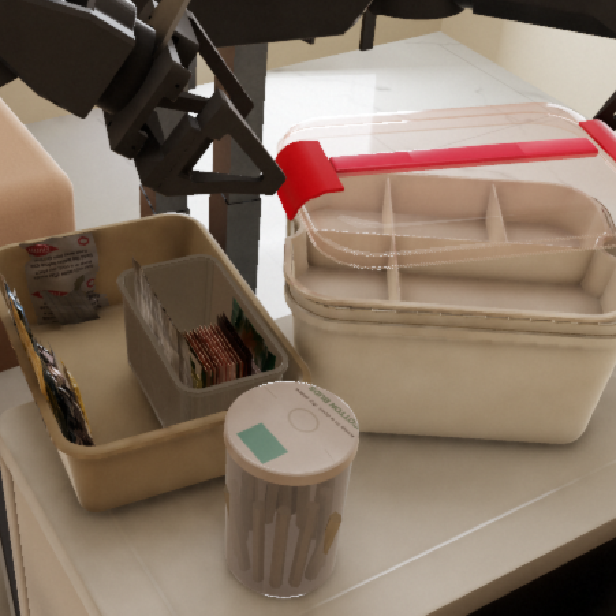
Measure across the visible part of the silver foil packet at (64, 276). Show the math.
True size ≈ 5.9 cm
Edges: (27, 285), (98, 269)
Size in pixels = sqrt((98 - 27)^2 + (285 - 269)^2) = 73 px
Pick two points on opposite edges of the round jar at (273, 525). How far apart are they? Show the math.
True size ≈ 7.3 cm
Edges: (225, 521), (339, 531)
Size in pixels = sqrt((339 - 225)^2 + (531 - 521)^2) = 114 px
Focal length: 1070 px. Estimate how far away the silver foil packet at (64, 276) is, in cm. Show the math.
Distance from the camera = focal length * true size / size in pixels = 1070 * 5.9 / 73 = 86.5 cm
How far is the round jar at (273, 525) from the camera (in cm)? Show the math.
Distance from the camera = focal length * true size / size in pixels = 1070 * 7.3 / 114 = 68.5 cm
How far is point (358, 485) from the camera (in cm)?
75.8
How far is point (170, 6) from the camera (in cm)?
62.9
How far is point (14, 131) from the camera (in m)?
2.334
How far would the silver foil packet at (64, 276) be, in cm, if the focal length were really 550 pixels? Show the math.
Distance from the camera = focal length * true size / size in pixels = 550 * 5.9 / 73 = 44.5 cm
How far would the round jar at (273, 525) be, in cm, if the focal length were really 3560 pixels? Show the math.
Distance from the camera = focal length * true size / size in pixels = 3560 * 7.3 / 114 = 228.0 cm
